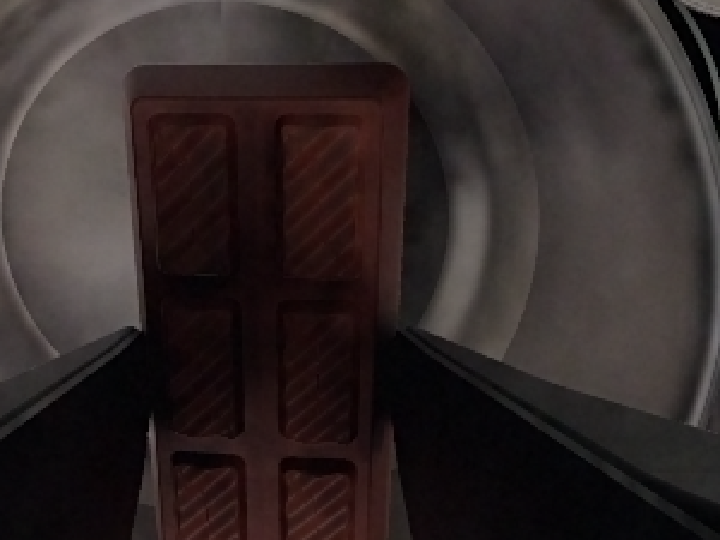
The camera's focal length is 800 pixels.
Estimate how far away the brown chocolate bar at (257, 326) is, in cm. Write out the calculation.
Actual size ≈ 3.2 cm
Edges: (142, 326), (397, 326)
Size in the image = 397 − 142 = 255 px
Depth = focal length × actual size ÷ size in the image = 800 × 3.2 ÷ 255 = 10.0 cm
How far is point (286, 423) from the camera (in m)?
0.10
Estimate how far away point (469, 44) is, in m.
0.12
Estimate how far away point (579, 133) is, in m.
0.10
